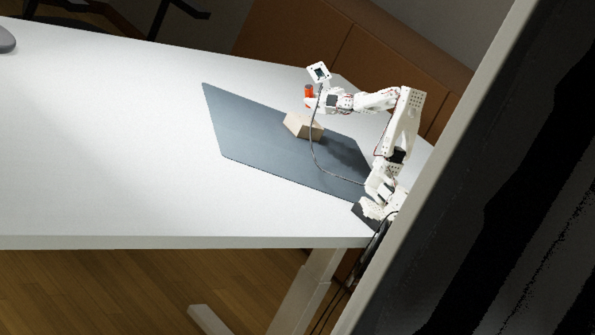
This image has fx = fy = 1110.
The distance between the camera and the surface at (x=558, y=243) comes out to 1.55m.
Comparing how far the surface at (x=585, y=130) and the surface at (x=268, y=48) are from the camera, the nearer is the surface at (x=585, y=130).
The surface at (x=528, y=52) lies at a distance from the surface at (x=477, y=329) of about 0.47m.
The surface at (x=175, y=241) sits 1.76m from the camera.
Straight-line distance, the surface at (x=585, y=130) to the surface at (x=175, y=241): 0.68m.
